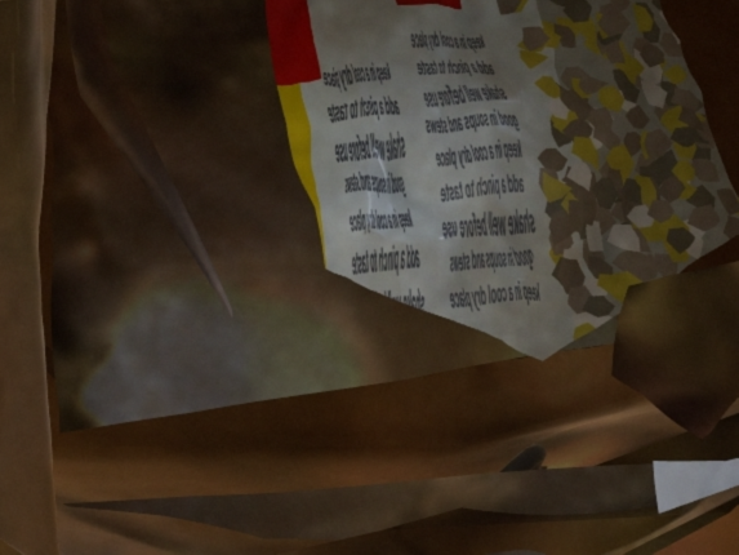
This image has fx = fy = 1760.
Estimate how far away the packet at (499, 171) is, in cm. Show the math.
Real size ~ 12.3 cm
Edges: (301, 182), (721, 160)
Size in pixels = sqrt((721 - 301)**2 + (182 - 160)**2) = 421 px
Depth = focal length * real size / size in pixels = 1760 * 12.3 / 421 = 51.4 cm
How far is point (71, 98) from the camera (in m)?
0.58
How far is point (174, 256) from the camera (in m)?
0.56
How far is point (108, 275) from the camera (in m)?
0.55
